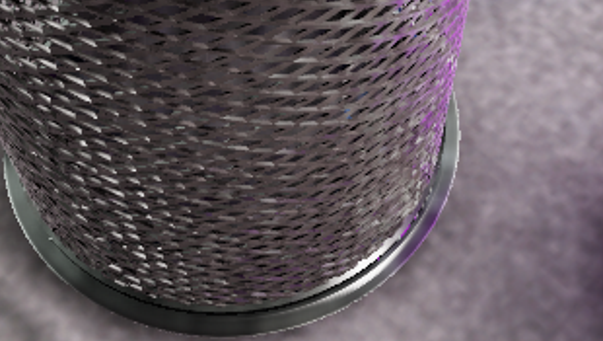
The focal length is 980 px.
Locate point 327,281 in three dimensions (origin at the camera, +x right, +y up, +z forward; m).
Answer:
(0.005, -0.019, 0.171)

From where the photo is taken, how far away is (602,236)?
0.183 m

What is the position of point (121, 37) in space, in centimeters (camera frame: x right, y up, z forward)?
(-1.9, 1.4, 10.6)

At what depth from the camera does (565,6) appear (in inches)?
8.29

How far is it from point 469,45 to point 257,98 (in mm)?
99

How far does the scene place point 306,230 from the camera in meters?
0.152

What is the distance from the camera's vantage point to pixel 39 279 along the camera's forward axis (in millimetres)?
180

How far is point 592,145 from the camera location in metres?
0.193

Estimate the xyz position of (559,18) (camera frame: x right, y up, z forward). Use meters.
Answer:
(0.055, 0.032, 0.209)

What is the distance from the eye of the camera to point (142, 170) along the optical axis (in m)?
0.130

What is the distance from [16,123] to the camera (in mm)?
135

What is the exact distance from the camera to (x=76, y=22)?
0.343 ft

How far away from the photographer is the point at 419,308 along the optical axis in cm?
17.6
